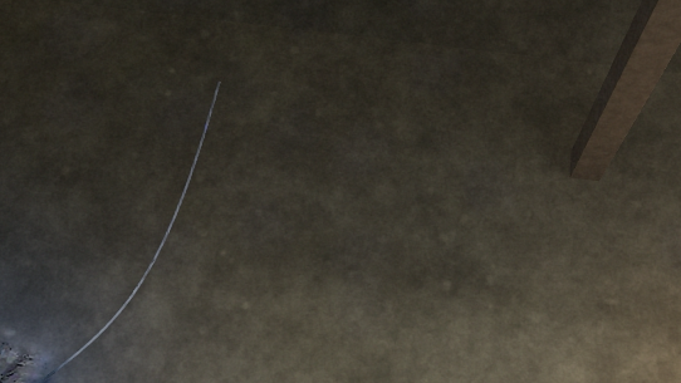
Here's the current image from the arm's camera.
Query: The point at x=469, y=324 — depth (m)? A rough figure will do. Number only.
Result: 1.07
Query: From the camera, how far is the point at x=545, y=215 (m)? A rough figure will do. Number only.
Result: 1.12
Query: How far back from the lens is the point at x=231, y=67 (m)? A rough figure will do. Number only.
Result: 1.23
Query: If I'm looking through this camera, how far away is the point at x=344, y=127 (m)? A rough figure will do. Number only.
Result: 1.19
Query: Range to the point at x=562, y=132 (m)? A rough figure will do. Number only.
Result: 1.17
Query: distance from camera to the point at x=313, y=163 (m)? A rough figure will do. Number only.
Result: 1.17
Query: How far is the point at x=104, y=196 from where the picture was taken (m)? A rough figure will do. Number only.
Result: 1.16
